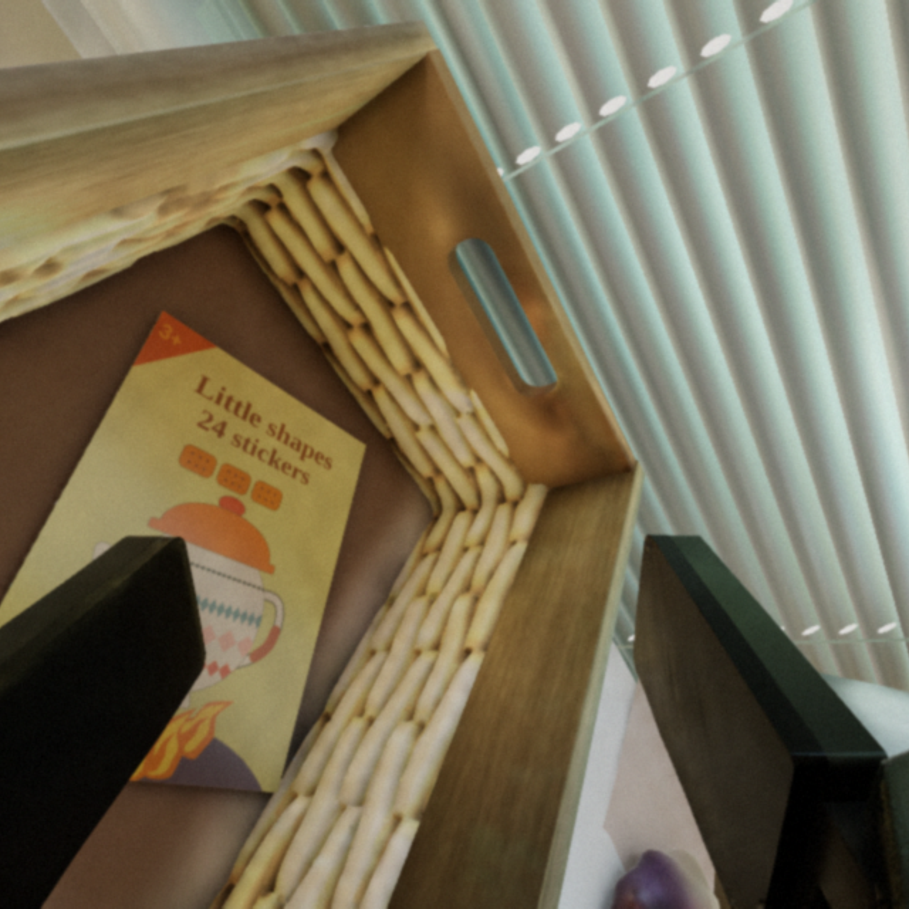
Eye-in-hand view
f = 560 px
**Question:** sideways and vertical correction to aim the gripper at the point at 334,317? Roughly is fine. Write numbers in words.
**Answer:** Left two inches, up one inch.

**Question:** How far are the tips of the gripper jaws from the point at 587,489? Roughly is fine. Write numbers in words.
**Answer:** Seven inches.

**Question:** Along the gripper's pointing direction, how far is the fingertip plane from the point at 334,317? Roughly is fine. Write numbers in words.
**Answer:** Seven inches.

